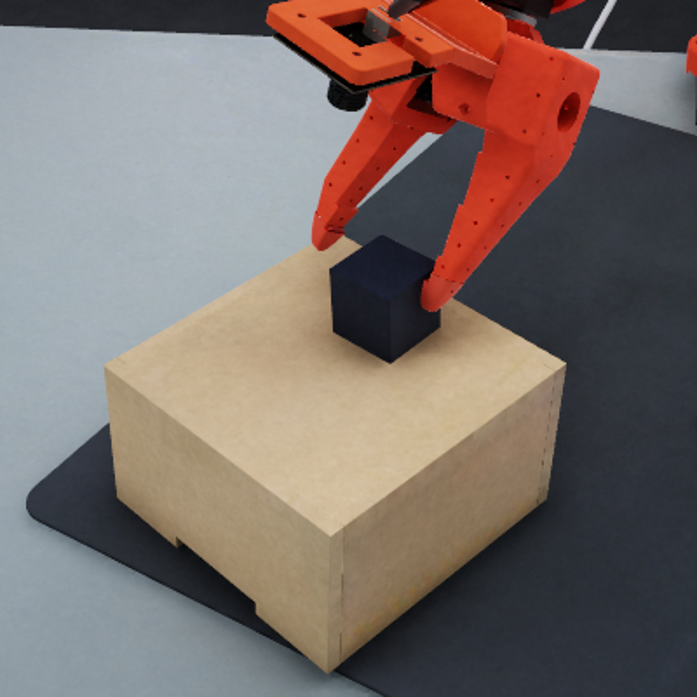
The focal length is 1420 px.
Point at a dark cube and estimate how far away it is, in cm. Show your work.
Location: (384, 265)
Opposite edges: (360, 346), (410, 247)
Size in the image = √((410 - 360)² + (346 - 247)²) = 111 px
Real size ≈ 4.1 cm
Depth = focal length × real size / size in the image = 1420 × 4.1 / 111 = 52.5 cm
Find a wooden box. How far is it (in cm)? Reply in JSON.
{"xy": [274, 493], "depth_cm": 47.0}
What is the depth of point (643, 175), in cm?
72.9
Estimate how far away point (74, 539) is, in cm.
55.4
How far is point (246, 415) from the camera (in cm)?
50.1
